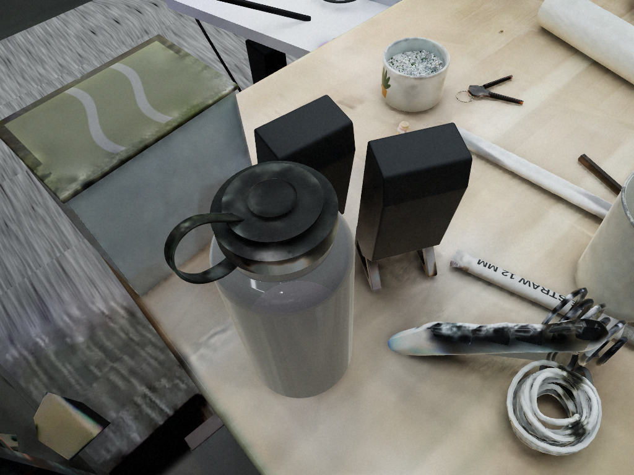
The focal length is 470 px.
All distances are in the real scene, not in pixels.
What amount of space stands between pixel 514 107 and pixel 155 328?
1.630ft

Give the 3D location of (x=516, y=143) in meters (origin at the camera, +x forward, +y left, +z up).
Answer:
(0.559, -0.237, 0.111)

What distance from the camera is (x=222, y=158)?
0.436 metres

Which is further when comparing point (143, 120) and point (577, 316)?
point (577, 316)

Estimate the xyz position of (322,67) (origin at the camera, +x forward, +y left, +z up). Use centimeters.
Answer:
(65.5, -0.8, 23.7)

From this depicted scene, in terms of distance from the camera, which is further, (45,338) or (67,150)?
(45,338)

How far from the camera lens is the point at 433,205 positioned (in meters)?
0.359

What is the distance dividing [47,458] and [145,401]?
0.267 m

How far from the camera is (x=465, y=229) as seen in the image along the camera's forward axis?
49.4 cm

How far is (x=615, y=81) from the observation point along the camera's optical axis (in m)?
0.613

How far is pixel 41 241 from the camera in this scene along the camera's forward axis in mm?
1708

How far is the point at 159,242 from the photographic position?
43.7 centimetres

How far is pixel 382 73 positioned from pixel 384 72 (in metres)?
0.013

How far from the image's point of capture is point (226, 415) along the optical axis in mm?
398

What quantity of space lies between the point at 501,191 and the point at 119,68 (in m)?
0.404

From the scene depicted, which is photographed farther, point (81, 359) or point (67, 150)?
point (81, 359)

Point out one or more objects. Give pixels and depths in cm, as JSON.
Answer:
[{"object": "box", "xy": [130, 121], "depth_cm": 37.3}, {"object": "white plant pot", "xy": [403, 62], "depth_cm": 58.8}, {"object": "wrapped straw", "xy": [493, 272], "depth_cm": 44.9}, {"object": "white rod", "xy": [571, 190], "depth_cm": 49.5}, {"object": "black speaker", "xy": [408, 183], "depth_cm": 33.1}]

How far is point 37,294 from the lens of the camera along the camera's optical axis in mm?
1591
